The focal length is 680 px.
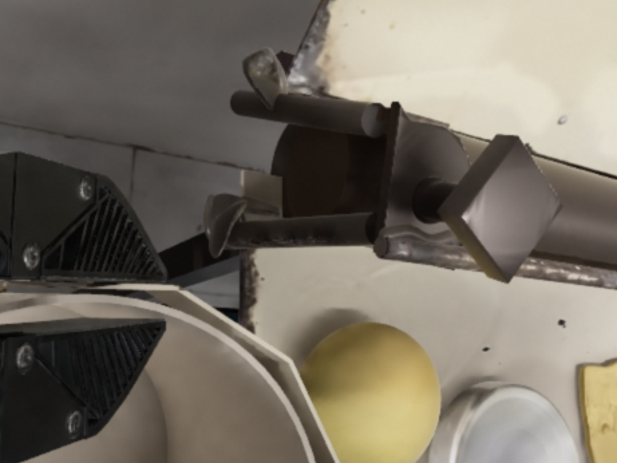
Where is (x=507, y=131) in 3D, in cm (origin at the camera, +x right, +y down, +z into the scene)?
(18.4, -9.2, 62.1)

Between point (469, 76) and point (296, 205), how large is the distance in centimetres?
21.4

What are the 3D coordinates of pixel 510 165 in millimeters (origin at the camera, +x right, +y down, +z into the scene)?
(96, -32, 321)

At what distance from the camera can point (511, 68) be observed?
57.3cm

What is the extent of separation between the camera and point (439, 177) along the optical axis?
38.8 centimetres

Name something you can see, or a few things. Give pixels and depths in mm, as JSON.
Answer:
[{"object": "dough sheeter", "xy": [404, 173], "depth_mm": 374}]

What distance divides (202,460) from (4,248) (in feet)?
0.588

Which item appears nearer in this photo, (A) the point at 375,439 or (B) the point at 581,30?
(A) the point at 375,439

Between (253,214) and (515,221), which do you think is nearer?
(515,221)

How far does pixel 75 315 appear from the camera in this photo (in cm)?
30.1

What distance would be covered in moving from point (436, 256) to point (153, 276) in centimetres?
22.1

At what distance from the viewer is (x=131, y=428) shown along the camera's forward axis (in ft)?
1.034

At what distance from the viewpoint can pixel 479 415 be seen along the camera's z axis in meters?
0.588

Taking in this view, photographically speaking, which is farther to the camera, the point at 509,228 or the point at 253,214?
the point at 253,214

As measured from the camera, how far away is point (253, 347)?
20.4 centimetres

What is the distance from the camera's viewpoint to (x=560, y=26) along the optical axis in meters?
0.559

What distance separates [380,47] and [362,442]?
29.0 cm

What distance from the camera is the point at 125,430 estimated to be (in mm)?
313
